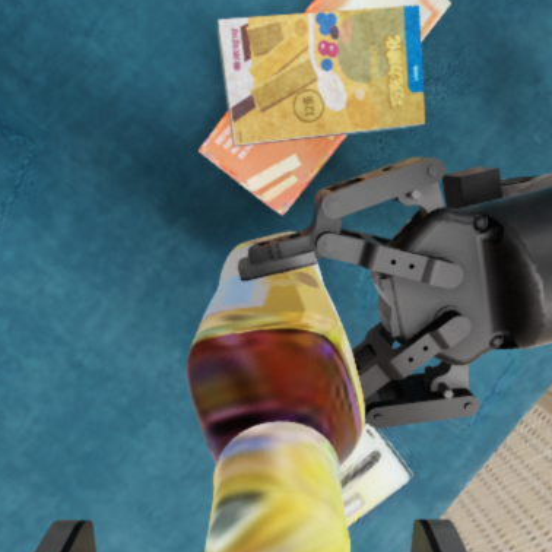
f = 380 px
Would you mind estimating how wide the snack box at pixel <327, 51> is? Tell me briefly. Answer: About 9.0 cm across.
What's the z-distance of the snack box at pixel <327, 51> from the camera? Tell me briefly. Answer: Depth: 28.1 cm.
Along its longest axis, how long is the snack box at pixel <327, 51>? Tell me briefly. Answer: around 15.2 cm
